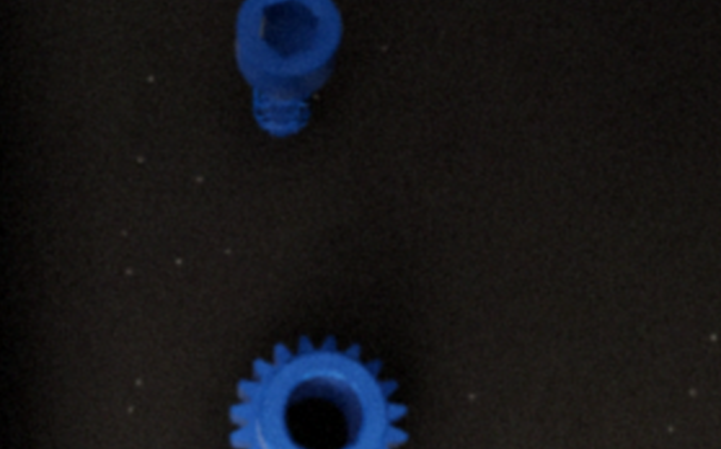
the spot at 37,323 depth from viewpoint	165mm.
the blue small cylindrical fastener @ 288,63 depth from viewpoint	148mm.
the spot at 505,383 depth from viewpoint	169mm.
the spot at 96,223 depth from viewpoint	170mm.
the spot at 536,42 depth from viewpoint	183mm.
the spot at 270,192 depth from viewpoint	173mm.
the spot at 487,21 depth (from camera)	183mm.
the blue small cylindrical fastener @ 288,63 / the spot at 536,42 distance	49mm.
